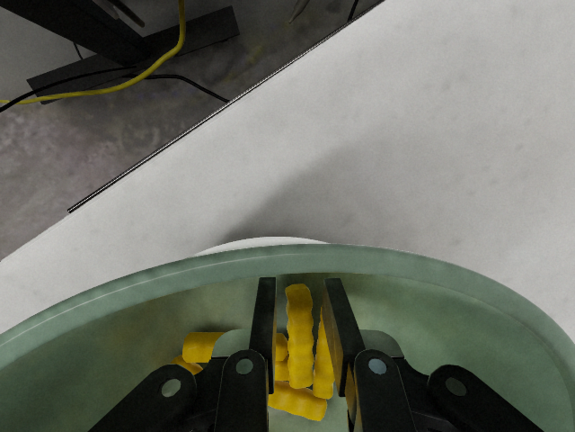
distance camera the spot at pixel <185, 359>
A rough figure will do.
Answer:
12 centimeters
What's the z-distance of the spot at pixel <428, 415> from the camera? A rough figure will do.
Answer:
7 centimeters
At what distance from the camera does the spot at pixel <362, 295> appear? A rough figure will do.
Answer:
13 centimeters
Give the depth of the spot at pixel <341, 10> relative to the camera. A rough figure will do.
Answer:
88 centimeters
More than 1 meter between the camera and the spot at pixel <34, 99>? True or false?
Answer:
false
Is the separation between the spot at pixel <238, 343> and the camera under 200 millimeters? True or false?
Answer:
true
